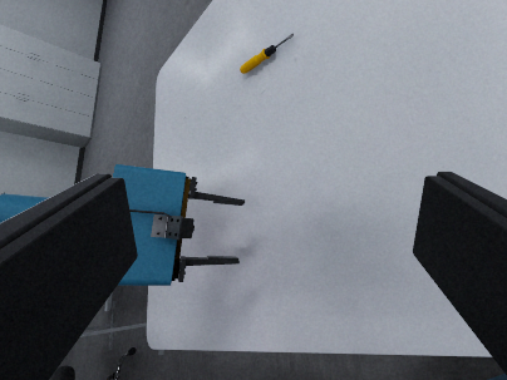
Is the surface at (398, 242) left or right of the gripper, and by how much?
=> 13.1 centimeters right.
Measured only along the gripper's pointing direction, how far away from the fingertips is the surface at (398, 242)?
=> About 20.0 centimeters.
